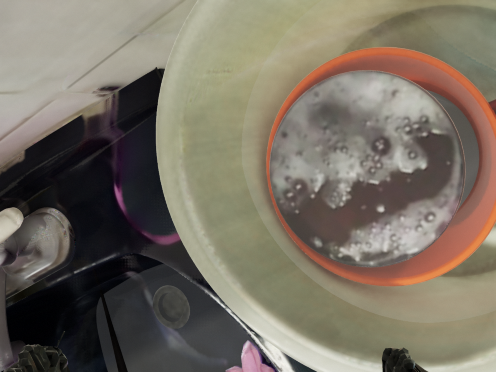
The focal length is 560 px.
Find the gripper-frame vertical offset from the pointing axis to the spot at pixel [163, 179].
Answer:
6.5 centimetres down
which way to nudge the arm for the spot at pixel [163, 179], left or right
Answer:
left
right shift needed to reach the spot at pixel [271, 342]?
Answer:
yes
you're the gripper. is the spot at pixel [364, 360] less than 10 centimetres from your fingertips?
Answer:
no
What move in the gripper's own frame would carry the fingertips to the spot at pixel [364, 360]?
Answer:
6.5 centimetres right, 13.4 centimetres down, 14.7 centimetres forward
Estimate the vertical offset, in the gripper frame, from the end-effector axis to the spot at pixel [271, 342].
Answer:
14.1 centimetres down
